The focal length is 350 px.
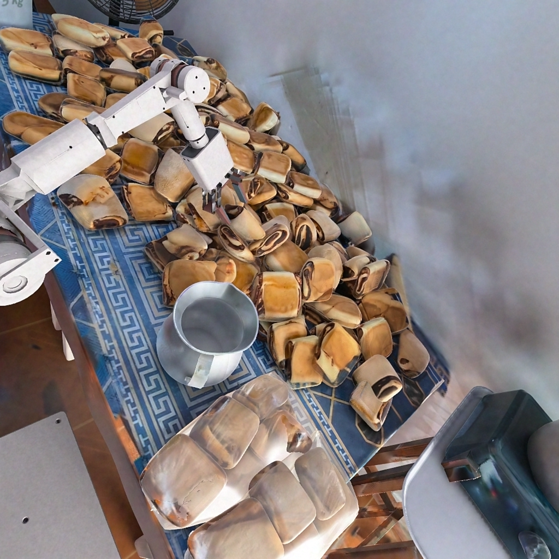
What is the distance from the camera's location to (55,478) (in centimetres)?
78.0

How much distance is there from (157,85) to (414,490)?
0.849 meters

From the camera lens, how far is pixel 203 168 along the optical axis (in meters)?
0.652

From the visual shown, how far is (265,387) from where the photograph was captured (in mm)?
666

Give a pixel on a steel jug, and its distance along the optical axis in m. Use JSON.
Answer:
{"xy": [208, 343], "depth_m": 0.760}

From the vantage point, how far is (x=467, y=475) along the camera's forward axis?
2.332ft

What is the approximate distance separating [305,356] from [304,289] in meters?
0.160

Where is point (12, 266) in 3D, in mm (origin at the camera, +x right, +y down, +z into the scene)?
(-281, -14, 366)

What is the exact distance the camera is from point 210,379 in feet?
2.130

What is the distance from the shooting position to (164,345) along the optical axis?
0.637m

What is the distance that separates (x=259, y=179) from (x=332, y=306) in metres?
0.416

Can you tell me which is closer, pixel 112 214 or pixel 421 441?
pixel 112 214

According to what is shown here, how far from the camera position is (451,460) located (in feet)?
2.432

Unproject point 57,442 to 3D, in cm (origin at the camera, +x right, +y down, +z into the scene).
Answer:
(-52.1, 38.3, 81.7)

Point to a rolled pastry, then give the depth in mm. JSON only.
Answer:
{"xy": [366, 278], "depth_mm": 914}

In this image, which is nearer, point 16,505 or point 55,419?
point 16,505

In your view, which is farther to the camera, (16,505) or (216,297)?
(16,505)

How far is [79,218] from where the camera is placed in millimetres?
750

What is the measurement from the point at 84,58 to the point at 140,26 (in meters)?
0.261
